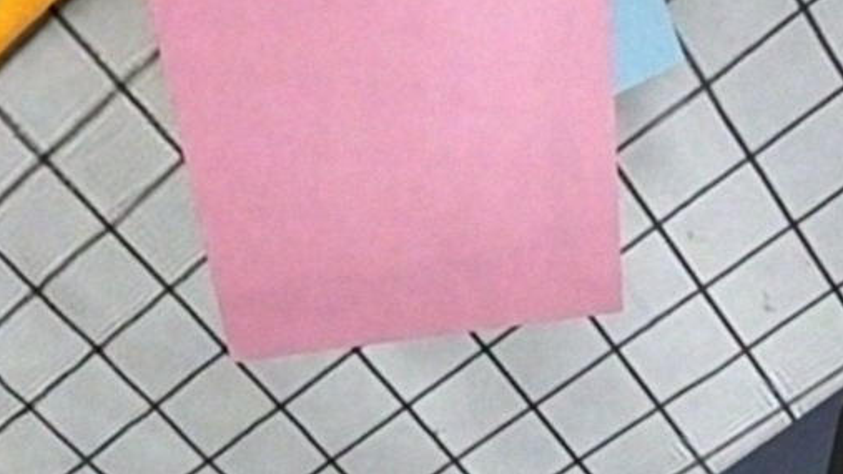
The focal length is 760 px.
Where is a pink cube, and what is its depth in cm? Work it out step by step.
Pixel: (325, 160)
Edges: (183, 154), (613, 87)
Apparent size = sqrt((613 - 183)**2 + (154 - 87)**2) = 435 px
Physical size ~ 7.0 cm
Depth = focal length * physical size / apparent size = 760 * 7.0 / 435 = 12.2 cm
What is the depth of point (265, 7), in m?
0.117
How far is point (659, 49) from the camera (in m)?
0.251
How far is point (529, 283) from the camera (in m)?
0.131
